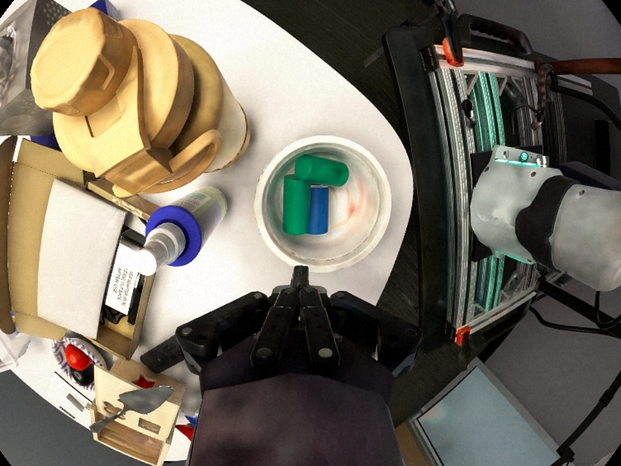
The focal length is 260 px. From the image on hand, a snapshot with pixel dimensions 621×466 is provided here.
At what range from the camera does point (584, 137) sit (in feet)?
1.262

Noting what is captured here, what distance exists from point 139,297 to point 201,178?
0.621ft

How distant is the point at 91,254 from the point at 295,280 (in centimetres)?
29.1

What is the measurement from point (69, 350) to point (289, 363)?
1.614ft

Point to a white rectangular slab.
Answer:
[82,249]

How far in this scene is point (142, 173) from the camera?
0.289 feet

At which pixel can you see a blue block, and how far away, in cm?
(318, 197), 30.1 cm

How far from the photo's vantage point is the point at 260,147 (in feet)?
1.008

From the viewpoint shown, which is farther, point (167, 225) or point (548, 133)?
point (548, 133)

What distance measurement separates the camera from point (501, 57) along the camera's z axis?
271 mm

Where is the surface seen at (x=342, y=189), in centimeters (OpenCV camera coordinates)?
(4.2, -5.7, 33.7)

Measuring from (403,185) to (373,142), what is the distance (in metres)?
0.076

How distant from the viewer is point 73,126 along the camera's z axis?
0.212 ft

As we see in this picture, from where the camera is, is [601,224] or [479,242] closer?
[601,224]

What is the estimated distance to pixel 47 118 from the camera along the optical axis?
161 mm

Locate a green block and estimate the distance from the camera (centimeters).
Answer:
(294, 200), 28.4 centimeters

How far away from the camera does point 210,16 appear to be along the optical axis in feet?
0.793

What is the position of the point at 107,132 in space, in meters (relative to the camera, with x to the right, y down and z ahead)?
(-0.074, -0.037, 0.070)

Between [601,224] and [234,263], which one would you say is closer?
[601,224]

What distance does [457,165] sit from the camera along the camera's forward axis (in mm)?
314
